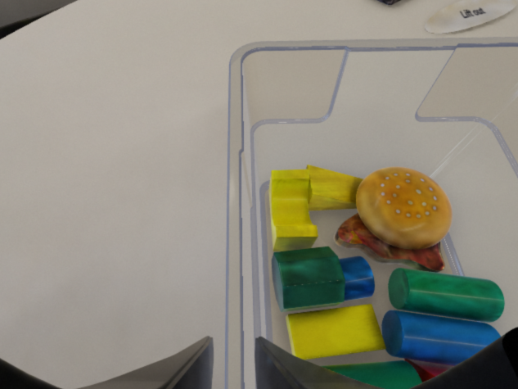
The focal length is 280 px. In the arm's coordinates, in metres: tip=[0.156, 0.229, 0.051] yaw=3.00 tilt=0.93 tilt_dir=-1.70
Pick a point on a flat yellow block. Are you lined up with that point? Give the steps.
Flat yellow block: at (349, 337)
Where the gripper would land, going straight down: (236, 352)
Error right in the image ~ 0.075 m
Error up in the image ~ 0.009 m
Image right, in the arm's axes = (cos(yaw), sin(yaw)) = (cos(3.00), sin(3.00)) = (-0.990, 0.141)
Image up, in the arm's axes = (-sin(yaw), cos(yaw)) = (-0.141, -0.990)
Move = error right * image right + error up * image up = 0.075 * (-0.990, 0.141) + 0.009 * (-0.141, -0.990) = (-0.076, 0.002) m
New position = tip + move = (0.156, 0.229) + (-0.076, 0.002) = (0.080, 0.231) m
Length of the move = sqrt((-0.076)**2 + 0.002**2) = 0.076 m
Lined up (within 0.02 m)? 0.076 >= 0.02, so no
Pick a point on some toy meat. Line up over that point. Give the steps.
Toy meat: at (353, 228)
Where the gripper would land, going straight down: (236, 352)
Error right in the image ~ 0.092 m
Error up in the image ~ 0.089 m
Image right, in the arm's axes = (cos(yaw), sin(yaw)) = (cos(3.00), sin(3.00)) = (-0.990, 0.141)
Image up, in the arm's axes = (-sin(yaw), cos(yaw)) = (-0.141, -0.990)
Move = error right * image right + error up * image up = 0.092 * (-0.990, 0.141) + 0.089 * (-0.141, -0.990) = (-0.104, -0.075) m
New position = tip + move = (0.156, 0.229) + (-0.104, -0.075) = (0.052, 0.154) m
Length of the move = sqrt((-0.104)**2 + (-0.075)**2) = 0.128 m
Lined up before the move (within 0.02 m)? 0.128 >= 0.02, so no
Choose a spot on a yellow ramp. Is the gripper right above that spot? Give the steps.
Yellow ramp: at (320, 186)
Where the gripper would land, going straight down: (236, 352)
Error right in the image ~ 0.067 m
Error up in the image ~ 0.121 m
Image right, in the arm's axes = (cos(yaw), sin(yaw)) = (cos(3.00), sin(3.00)) = (-0.990, 0.141)
Image up, in the arm's axes = (-sin(yaw), cos(yaw)) = (-0.141, -0.990)
Move = error right * image right + error up * image up = 0.067 * (-0.990, 0.141) + 0.121 * (-0.141, -0.990) = (-0.083, -0.110) m
New position = tip + move = (0.156, 0.229) + (-0.083, -0.110) = (0.073, 0.119) m
Length of the move = sqrt((-0.083)**2 + (-0.110)**2) = 0.138 m
Lined up (within 0.02 m)? 0.138 >= 0.02, so no
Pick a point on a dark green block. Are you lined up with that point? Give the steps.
Dark green block: at (299, 291)
Where the gripper would land, going straight down: (236, 352)
Error right in the image ~ 0.039 m
Error up in the image ~ 0.035 m
Image right, in the arm's axes = (cos(yaw), sin(yaw)) = (cos(3.00), sin(3.00)) = (-0.990, 0.141)
Image up, in the arm's axes = (-sin(yaw), cos(yaw)) = (-0.141, -0.990)
Move = error right * image right + error up * image up = 0.039 * (-0.990, 0.141) + 0.035 * (-0.141, -0.990) = (-0.044, -0.029) m
New position = tip + move = (0.156, 0.229) + (-0.044, -0.029) = (0.112, 0.200) m
Length of the move = sqrt((-0.044)**2 + (-0.029)**2) = 0.053 m
Lined up (within 0.02 m)? 0.053 >= 0.02, so no
